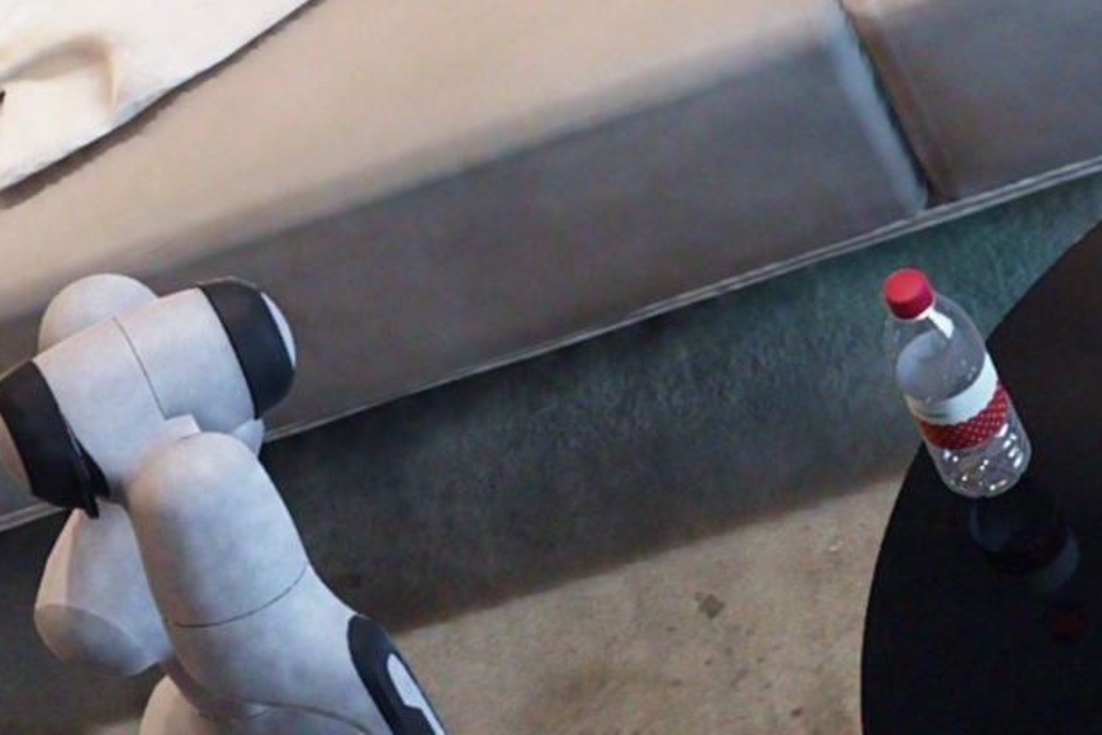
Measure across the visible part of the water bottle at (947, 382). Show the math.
Actual size ≈ 6.3 cm
Endpoints: (907, 402), (991, 362)
Size in pixels = √((991 − 907)² + (402 − 362)²) = 93 px
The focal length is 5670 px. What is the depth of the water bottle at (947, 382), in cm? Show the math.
Distance from the camera = focal length × actual size ÷ size in pixels = 5670 × 6.3 ÷ 93 = 384.1 cm
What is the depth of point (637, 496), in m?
4.569
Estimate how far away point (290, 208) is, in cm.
434.3
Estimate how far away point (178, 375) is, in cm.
391.5
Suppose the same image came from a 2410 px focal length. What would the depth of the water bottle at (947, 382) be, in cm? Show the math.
Distance from the camera = focal length × actual size ÷ size in pixels = 2410 × 6.3 ÷ 93 = 163.3 cm
